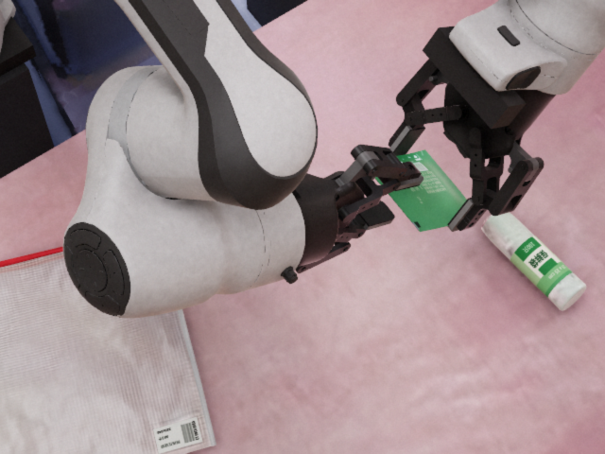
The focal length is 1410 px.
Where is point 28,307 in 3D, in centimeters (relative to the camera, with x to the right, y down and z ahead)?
(-26.8, 7.9, 137.9)

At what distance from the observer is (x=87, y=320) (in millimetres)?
1375

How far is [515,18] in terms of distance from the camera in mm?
1120

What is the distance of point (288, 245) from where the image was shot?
1069mm

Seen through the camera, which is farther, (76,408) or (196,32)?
(76,408)

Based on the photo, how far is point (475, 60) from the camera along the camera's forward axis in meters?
1.098

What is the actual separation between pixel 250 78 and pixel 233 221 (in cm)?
14.6

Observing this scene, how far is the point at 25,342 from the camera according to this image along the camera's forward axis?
1.362 m

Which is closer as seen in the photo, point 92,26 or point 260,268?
point 260,268

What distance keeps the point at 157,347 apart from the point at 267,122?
48.3 cm

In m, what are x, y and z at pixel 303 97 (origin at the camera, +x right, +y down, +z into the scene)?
(0.001, -0.088, 0.955)

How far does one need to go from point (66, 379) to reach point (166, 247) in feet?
1.337

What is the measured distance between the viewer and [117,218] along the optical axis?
97.4 cm

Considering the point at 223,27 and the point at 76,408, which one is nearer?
the point at 223,27

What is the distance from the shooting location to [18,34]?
4.931 feet

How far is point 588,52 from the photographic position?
3.666 ft

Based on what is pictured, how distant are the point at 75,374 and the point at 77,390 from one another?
16 mm
